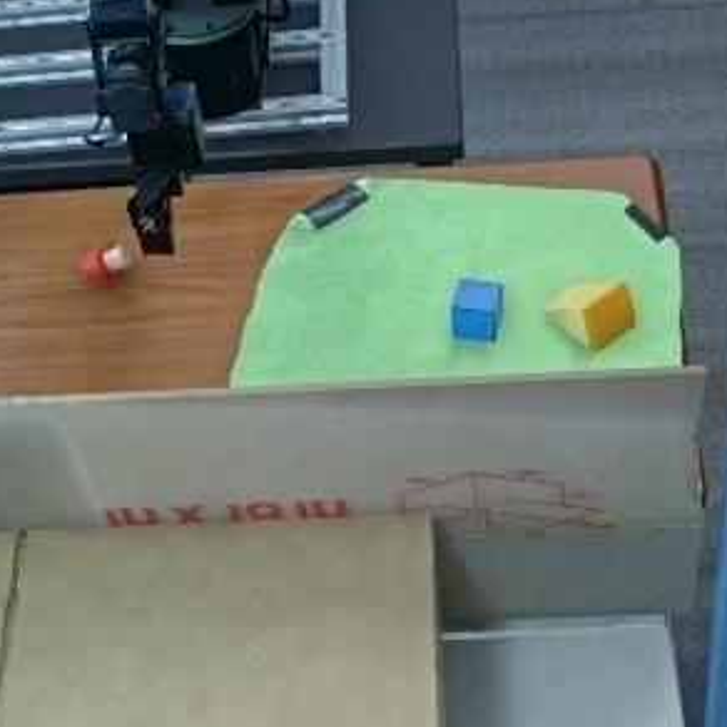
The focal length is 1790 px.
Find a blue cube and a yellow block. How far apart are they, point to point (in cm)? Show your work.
Blue cube: pixel (474, 314), depth ≈ 117.7 cm
Yellow block: pixel (601, 302), depth ≈ 116.5 cm
Gap across the image ≈ 8.2 cm
Depth gap = 117.7 - 116.5 = 1.2 cm
Distance = √(gap across the image² + depth gap²) = √(8.2² + 1.2²) = 8.3 cm
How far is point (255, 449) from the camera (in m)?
1.014
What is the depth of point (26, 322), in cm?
124.7
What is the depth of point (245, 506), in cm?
106.9
